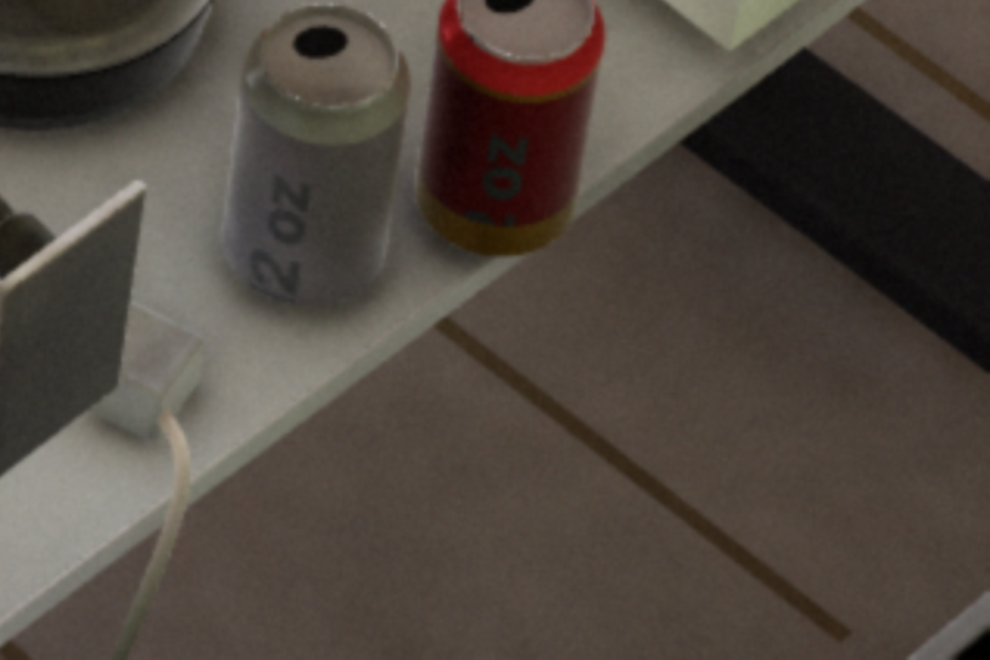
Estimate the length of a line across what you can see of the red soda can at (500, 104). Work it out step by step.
Physical size: about 6.5 cm
Edges: (427, 92), (590, 119)
Size in the image = sqrt((590 - 427)^2 + (119 - 92)^2) = 165 px
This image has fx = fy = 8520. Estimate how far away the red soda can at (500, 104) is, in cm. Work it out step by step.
Distance from the camera = focal length * physical size / size in the image = 8520 * 6.5 / 165 = 335.6 cm
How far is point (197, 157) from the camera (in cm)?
343.1
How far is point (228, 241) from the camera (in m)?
3.378
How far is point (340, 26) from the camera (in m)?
3.325
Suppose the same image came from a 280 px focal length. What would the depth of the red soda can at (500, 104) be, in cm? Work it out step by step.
Distance from the camera = focal length * physical size / size in the image = 280 * 6.5 / 165 = 11.0 cm
